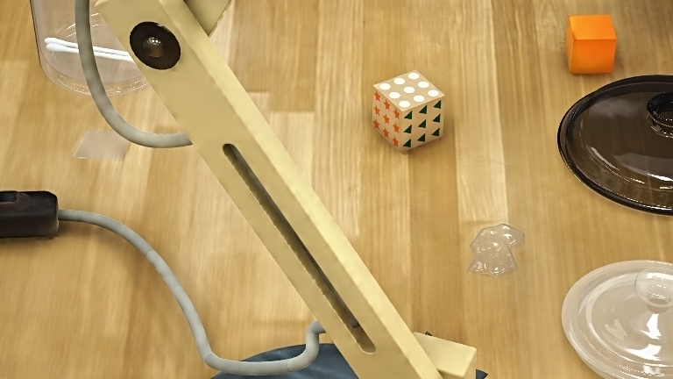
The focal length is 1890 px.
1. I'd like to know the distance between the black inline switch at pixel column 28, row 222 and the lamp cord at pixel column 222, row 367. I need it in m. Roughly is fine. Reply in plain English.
Looks like 0.18 m.
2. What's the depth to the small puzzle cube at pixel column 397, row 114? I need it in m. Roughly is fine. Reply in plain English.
1.05 m.
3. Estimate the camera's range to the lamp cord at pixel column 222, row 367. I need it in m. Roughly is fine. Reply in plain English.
0.86 m.
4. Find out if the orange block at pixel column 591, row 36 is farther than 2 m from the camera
no
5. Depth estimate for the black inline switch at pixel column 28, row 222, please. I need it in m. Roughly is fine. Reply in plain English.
Looks like 1.00 m.
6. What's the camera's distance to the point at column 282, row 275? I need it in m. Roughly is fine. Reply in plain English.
That's 0.99 m.
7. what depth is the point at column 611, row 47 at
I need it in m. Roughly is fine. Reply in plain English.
1.12 m.
